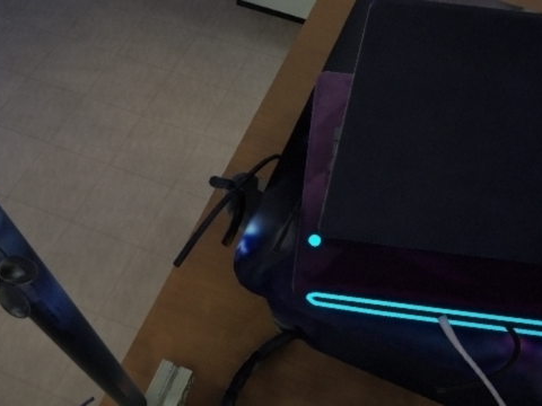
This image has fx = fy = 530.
Which is closer to where the photo was taken from, pixel <43, 153> or the thick cord seen at <272, 344>?
Answer:
thick cord seen at <272, 344>
How far off is pixel <107, 226> from whoever took this picture in m? Just the number.
Answer:
1.63
Pixel <160, 162> — depth in m? Just the number.
Answer:
1.76
distance from pixel <43, 153> to the thick cord seen at <272, 344> in m? Just the number.
Answer:
1.39
Which is at less depth: pixel <494, 241> or pixel <209, 151>?
Answer:
pixel <494, 241>
Estimate the distance from the camera to pixel <78, 255>. Report lengths in m. Just the number.
Answer:
1.58
